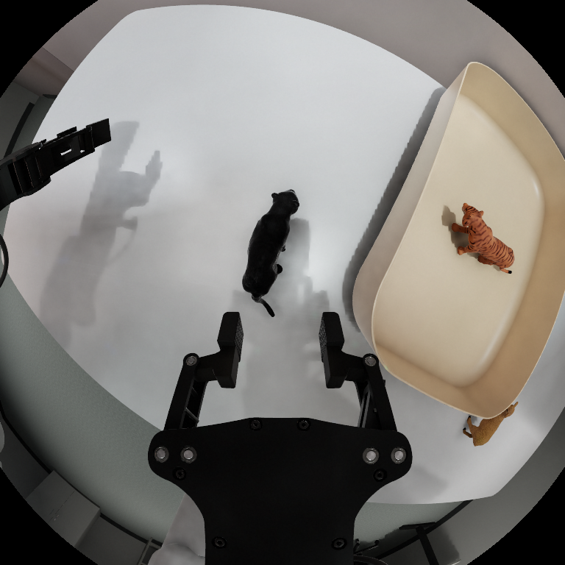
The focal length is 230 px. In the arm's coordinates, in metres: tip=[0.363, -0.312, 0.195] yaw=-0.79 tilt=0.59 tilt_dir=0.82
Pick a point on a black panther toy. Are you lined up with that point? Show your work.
Black panther toy: pixel (274, 224)
Where the gripper would land: (284, 295)
Error right in the picture ≈ -0.007 m
Error up in the picture ≈ 0.059 m
Picture right, in the arm's axes = (cos(yaw), sin(yaw)) = (cos(-0.79), sin(-0.79)) = (0.704, -0.710)
Picture up, in the arm's axes = (-sin(yaw), cos(yaw)) = (0.710, 0.704)
Move = error right × picture right + error up × picture up = -0.007 × (0.704, -0.710) + 0.059 × (0.710, 0.704) = (0.037, 0.047) m
New position = tip + move = (0.363, -0.312) + (0.037, 0.047) = (0.400, -0.265) m
Distance to move = √(0.037² + 0.047²) = 0.060 m
Lined up (within 0.02 m)? 0.060 ≥ 0.02, so no
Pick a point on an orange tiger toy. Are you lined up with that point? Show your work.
Orange tiger toy: pixel (496, 252)
Where the gripper would land: (284, 295)
Error right in the picture ≈ 0.203 m
Error up in the picture ≈ 0.047 m
Picture right, in the arm's axes = (cos(yaw), sin(yaw)) = (cos(-0.79), sin(-0.79)) = (0.704, -0.710)
Picture up, in the arm's axes = (-sin(yaw), cos(yaw)) = (0.710, 0.704)
Move = error right × picture right + error up × picture up = 0.203 × (0.704, -0.710) + 0.047 × (0.710, 0.704) = (0.176, -0.111) m
New position = tip + move = (0.363, -0.312) + (0.176, -0.111) = (0.539, -0.423) m
Distance to move = √(0.176² + (-0.111)²) = 0.208 m
Lined up (within 0.02 m)? 0.208 ≥ 0.02, so no
